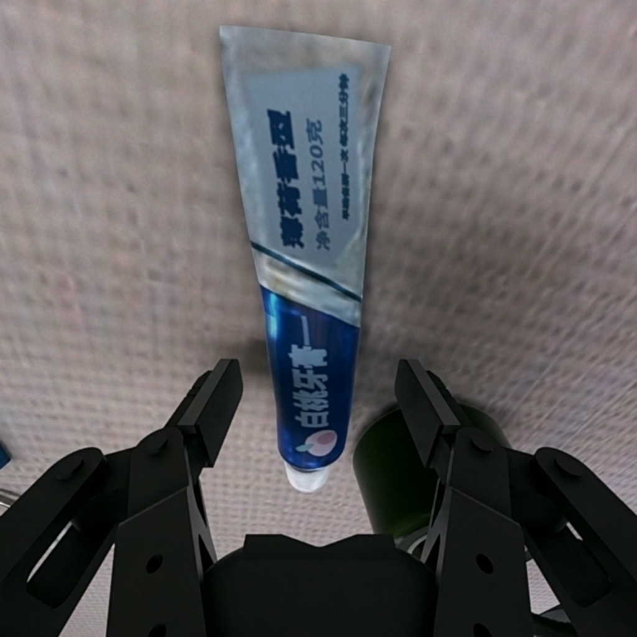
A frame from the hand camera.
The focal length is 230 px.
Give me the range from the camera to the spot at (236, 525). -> Approximately 20.8 centimeters
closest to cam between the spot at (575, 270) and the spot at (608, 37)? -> The spot at (608, 37)
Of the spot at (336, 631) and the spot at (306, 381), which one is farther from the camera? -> The spot at (306, 381)
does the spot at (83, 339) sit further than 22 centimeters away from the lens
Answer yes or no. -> No
